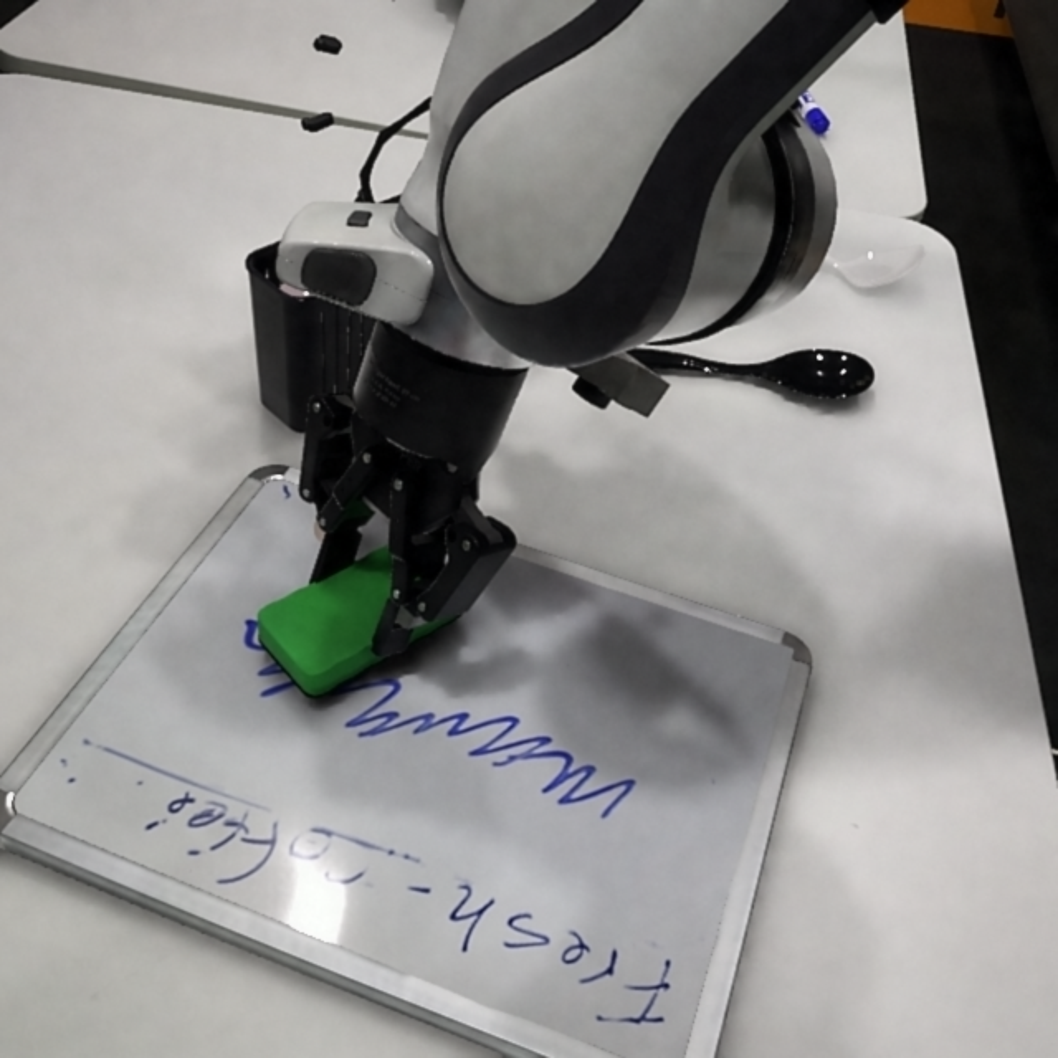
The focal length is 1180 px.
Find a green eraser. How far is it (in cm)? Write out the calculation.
Position in the image: (318, 642)
Opposite edges: (318, 583), (363, 672)
Size in the image = √((363 − 318)² + (672 − 583)²) = 100 px
True size ≈ 5.6 cm
Distance = focal length × true size / size in the image = 1180 × 5.6 / 100 = 66.1 cm
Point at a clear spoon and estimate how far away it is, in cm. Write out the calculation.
Position in the image: (888, 268)
Opposite edges: (840, 271), (920, 263)
Size in the image = √((920 − 840)² + (271 − 263)²) = 80 px
True size ≈ 6.5 cm
Distance = focal length × true size / size in the image = 1180 × 6.5 / 80 = 95.9 cm
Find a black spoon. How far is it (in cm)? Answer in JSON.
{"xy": [842, 379], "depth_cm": 87.9}
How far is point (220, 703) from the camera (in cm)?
61.6
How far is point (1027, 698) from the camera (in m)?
0.687
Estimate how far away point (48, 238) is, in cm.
92.3
